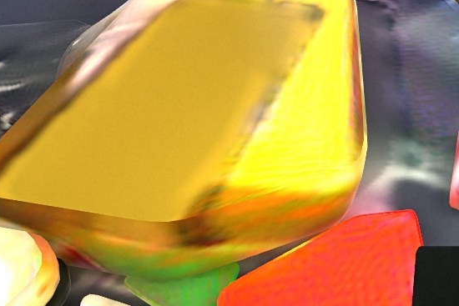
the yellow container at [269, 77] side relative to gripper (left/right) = right
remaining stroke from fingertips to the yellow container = 133 millimeters
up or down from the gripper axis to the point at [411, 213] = down
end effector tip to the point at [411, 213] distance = 138 millimeters
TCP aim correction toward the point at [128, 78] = left by 25 millimeters, up by 34 millimeters
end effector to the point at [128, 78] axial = 133 millimeters
